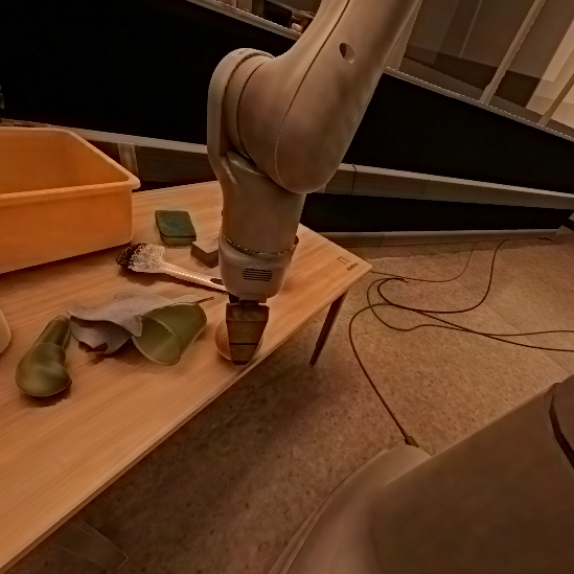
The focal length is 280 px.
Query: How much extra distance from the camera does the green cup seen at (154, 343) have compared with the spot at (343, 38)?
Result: The green cup seen at (154, 343) sits 221 mm further back.
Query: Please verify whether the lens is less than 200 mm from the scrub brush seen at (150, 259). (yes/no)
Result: no
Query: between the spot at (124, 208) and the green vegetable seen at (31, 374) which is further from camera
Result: The spot at (124, 208) is further.
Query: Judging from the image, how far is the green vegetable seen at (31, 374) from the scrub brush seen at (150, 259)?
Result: Around 245 mm.
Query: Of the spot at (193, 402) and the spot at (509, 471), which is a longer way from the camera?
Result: The spot at (193, 402) is the farther one.
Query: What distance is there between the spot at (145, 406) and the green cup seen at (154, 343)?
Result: That's roughly 96 mm.
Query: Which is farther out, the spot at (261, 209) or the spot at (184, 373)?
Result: My answer is the spot at (184, 373).
